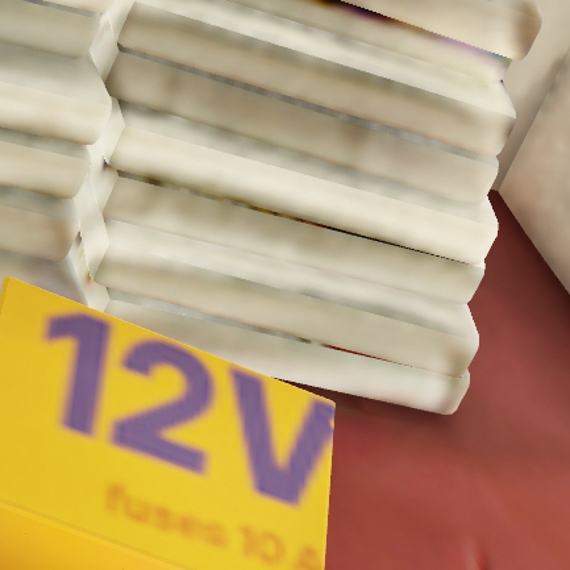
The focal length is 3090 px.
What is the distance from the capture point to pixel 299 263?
56.2cm

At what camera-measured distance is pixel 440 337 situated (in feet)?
1.87

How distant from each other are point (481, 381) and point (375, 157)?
2.75 inches

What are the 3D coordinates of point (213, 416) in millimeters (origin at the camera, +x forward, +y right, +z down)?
(500, -12, 21)

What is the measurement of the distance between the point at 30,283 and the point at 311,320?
63mm

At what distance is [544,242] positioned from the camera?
65.2 cm

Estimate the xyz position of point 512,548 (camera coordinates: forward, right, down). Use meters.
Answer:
(0.565, 0.042, 0.048)

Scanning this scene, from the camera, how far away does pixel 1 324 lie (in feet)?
1.62

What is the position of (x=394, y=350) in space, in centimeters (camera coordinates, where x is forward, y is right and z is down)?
(56.9, 2.0, 1.2)

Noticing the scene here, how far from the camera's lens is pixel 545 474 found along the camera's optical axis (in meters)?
0.59

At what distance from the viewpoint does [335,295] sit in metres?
0.56

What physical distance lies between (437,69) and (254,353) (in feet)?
0.20

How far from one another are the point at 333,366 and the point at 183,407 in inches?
3.01

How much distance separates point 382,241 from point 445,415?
0.04 metres

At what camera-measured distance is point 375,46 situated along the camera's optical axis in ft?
1.80

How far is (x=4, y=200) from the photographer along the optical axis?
1.699 ft

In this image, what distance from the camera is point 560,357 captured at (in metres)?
0.62
